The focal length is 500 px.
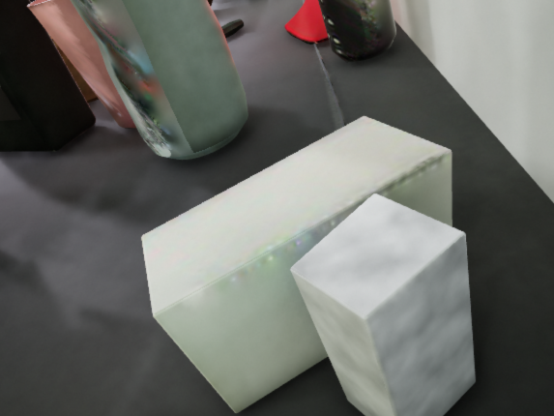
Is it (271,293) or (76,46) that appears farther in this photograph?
(76,46)

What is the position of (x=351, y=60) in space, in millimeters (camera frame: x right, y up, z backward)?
(67, 133, -448)

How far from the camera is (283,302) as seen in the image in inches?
6.70

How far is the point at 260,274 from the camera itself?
0.160 m

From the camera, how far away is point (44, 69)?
1.551 feet

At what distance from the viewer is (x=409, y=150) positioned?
0.181 meters

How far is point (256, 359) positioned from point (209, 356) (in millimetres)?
19

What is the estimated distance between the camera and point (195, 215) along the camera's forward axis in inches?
7.47

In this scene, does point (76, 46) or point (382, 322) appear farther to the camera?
point (76, 46)

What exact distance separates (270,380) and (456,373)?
67 mm

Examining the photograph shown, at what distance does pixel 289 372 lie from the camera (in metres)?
0.188

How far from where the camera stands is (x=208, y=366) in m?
0.168

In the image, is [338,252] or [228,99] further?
[228,99]

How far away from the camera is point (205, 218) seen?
18.6 cm

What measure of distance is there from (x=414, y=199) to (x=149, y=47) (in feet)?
0.720

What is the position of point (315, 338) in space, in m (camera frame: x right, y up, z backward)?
(0.014, -0.048, -0.185)

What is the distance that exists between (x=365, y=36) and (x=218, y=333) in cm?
33.6
